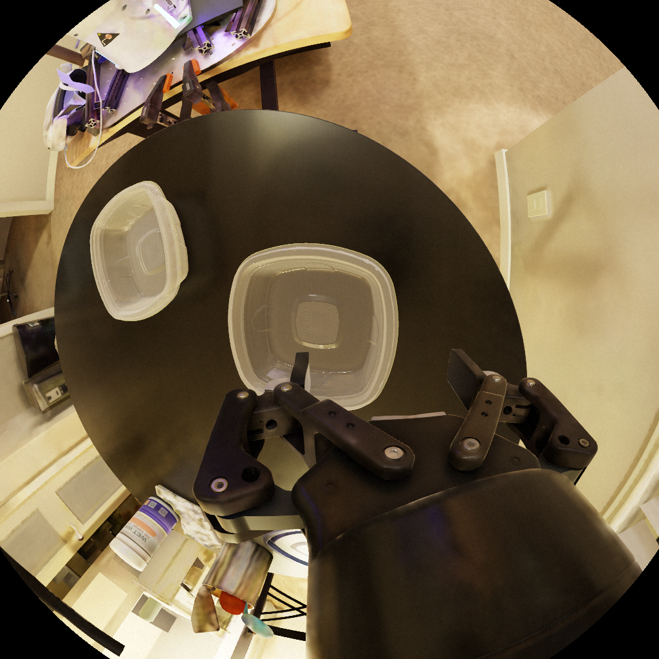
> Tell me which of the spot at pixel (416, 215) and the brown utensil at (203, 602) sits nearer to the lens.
The nearer one is the spot at pixel (416, 215).
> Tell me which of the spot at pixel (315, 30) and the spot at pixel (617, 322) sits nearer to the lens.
The nearer one is the spot at pixel (315, 30).
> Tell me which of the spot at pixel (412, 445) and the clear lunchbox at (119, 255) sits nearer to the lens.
The nearer one is the spot at pixel (412, 445).
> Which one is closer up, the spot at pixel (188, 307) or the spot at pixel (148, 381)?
The spot at pixel (188, 307) is closer to the camera.
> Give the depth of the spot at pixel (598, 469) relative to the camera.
Close to 0.313 m.
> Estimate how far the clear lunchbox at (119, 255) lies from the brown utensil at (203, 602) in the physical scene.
~0.668 m
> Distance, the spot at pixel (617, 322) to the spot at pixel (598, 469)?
Roughly 0.306 m in a straight line.
